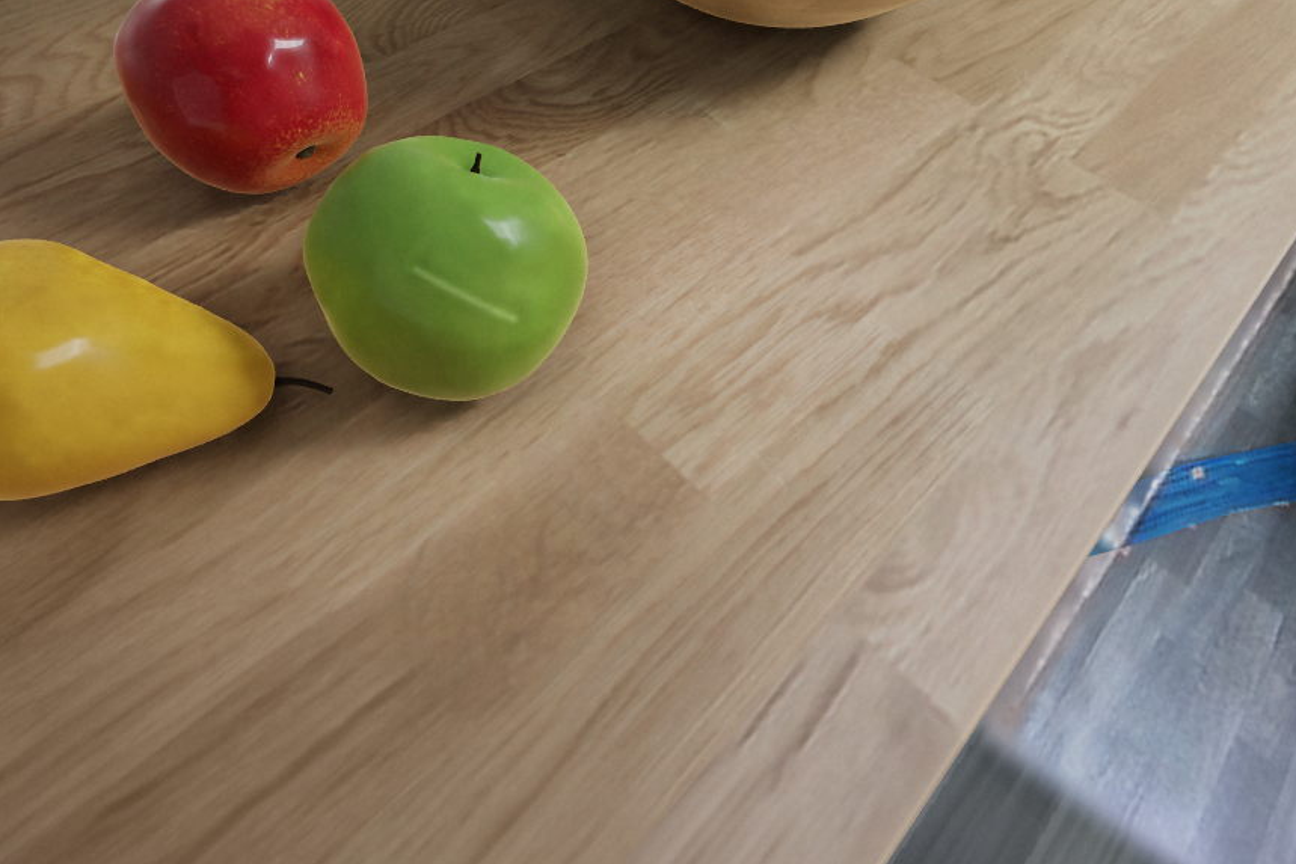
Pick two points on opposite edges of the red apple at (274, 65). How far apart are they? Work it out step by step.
Physical span ≈ 7.7 cm
Edges: (137, 120), (352, 34)
Apparent span = √((352 − 137)² + (120 − 34)²) = 232 px
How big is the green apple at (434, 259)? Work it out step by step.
Physical span ≈ 7.6 cm
Edges: (328, 188), (558, 342)
Apparent span = √((558 − 328)² + (342 − 188)²) = 277 px
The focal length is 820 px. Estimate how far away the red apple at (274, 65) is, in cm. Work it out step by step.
Distance from the camera = focal length × physical span / apparent span = 820 × 7.7 / 232 = 27.2 cm
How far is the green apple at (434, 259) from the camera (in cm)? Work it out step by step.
Distance from the camera = focal length × physical span / apparent span = 820 × 7.6 / 277 = 22.5 cm
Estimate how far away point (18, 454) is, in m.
0.197
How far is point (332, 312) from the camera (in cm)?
23.0
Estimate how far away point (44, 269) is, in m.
0.206
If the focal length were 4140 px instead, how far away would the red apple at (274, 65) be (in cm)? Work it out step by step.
Distance from the camera = focal length × physical span / apparent span = 4140 × 7.7 / 232 = 137.4 cm
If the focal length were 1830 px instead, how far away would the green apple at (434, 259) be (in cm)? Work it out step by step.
Distance from the camera = focal length × physical span / apparent span = 1830 × 7.6 / 277 = 50.2 cm
